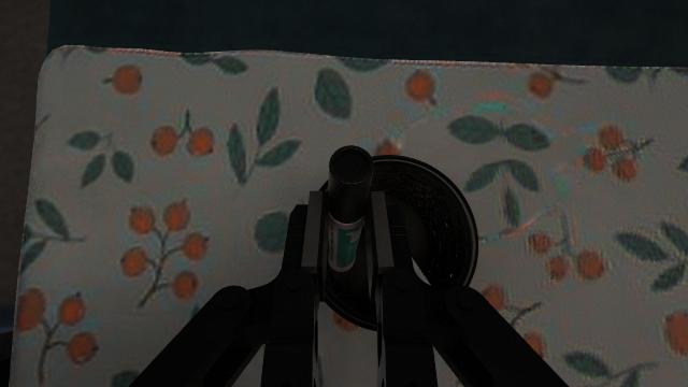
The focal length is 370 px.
spatial distance the surface at <499, 196> to the white teal marker @ <340, 261>: 14.9 centimetres
closer to viewer the white teal marker @ <340, 261> vs the surface at <48, 314>: the white teal marker @ <340, 261>
the surface at <141, 350>/the surface at <457, 342> farther from lens: the surface at <141, 350>
